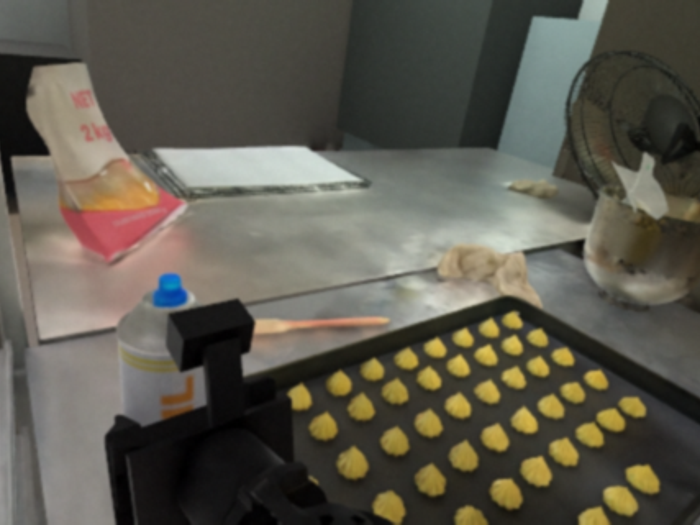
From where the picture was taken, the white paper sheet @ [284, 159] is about 164.8 centimeters away.
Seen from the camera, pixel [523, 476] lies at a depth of 57.0 centimeters.
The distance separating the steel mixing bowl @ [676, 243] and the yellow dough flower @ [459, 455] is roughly 61.2 centimeters.
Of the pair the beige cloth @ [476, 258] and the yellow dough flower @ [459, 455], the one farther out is the beige cloth.
